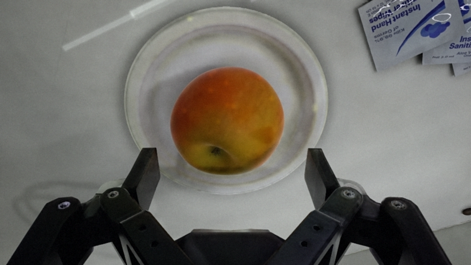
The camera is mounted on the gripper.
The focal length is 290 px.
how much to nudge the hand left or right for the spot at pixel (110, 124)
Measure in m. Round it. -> 0.10 metres to the left.
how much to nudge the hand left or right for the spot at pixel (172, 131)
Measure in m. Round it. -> 0.04 metres to the left.
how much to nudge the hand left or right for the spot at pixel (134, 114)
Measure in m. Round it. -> 0.07 metres to the left.
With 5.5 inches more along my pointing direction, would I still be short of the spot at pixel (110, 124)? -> No.
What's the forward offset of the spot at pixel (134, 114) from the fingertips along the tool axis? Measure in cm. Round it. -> About 4 centimetres.
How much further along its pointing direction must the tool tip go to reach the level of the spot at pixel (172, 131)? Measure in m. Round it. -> About 0.01 metres.
